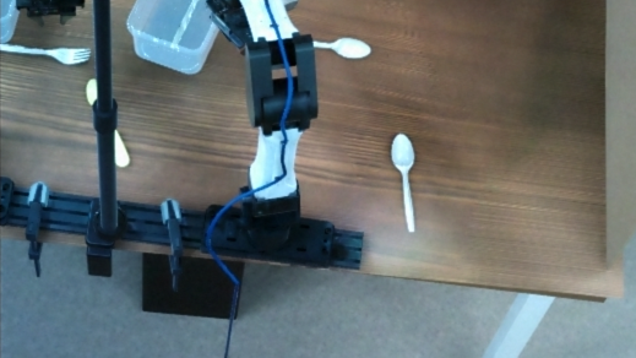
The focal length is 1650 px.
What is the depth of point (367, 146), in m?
2.732
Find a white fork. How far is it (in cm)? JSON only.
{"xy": [66, 58], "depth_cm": 270.7}
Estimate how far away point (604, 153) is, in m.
2.804
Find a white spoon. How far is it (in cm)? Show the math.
Location: (348, 52)
Edge pixels: (321, 47), (368, 47)
Size in pixels = 368 − 321 = 47 px
True size ≈ 8.1 cm
Depth = focal length × true size ÷ size in pixels = 1650 × 8.1 ÷ 47 = 284.4 cm
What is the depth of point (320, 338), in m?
3.340
